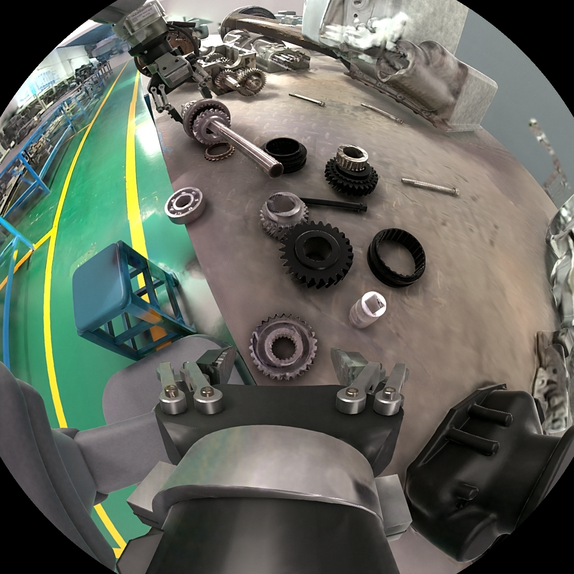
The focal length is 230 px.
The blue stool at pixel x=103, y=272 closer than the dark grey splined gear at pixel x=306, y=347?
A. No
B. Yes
A.

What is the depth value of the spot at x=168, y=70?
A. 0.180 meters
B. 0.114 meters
A.

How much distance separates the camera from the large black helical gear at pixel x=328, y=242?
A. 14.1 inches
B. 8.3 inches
B.

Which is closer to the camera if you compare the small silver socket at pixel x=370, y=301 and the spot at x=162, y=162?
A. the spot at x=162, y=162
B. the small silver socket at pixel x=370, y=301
B.

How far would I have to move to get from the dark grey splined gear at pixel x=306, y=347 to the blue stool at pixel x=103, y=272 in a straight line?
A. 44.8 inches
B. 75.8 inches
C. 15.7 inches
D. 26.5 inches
D.

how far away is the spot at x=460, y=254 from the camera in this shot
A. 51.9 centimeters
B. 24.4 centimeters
B.

